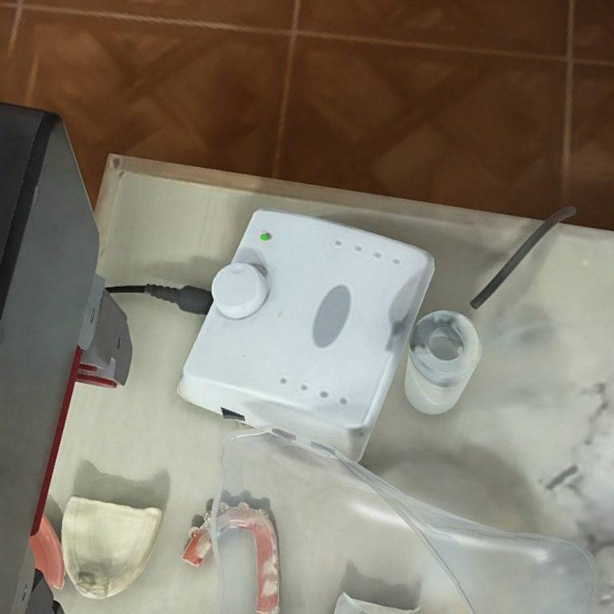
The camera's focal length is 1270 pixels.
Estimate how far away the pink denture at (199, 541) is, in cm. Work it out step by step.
Real size ≈ 3.3 cm
Edge pixels: (193, 565), (208, 510)
Apparent size = sqrt((208 - 193)^2 + (565 - 510)^2) = 57 px
Distance from the camera = focal length * real size / apparent size = 1270 * 3.3 / 57 = 73.5 cm
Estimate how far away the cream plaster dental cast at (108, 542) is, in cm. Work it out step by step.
Real size ≈ 5.6 cm
Edge pixels: (100, 598), (115, 504)
Apparent size = sqrt((115 - 100)^2 + (598 - 504)^2) = 95 px
Distance from the camera = focal length * real size / apparent size = 1270 * 5.6 / 95 = 74.9 cm
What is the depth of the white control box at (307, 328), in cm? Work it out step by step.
Real size ≈ 11.2 cm
Edge pixels: (212, 295), (399, 360)
Apparent size = sqrt((399 - 212)^2 + (360 - 295)^2) = 198 px
Distance from the camera = focal length * real size / apparent size = 1270 * 11.2 / 198 = 71.8 cm
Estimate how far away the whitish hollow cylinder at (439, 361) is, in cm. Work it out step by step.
Real size ≈ 4.0 cm
Edge pixels: (407, 358), (475, 366)
Apparent size = sqrt((475 - 407)^2 + (366 - 358)^2) = 68 px
Distance from the camera = focal length * real size / apparent size = 1270 * 4.0 / 68 = 74.7 cm
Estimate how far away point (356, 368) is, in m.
0.698
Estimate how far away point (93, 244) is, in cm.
42.9
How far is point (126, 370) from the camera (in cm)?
58.7
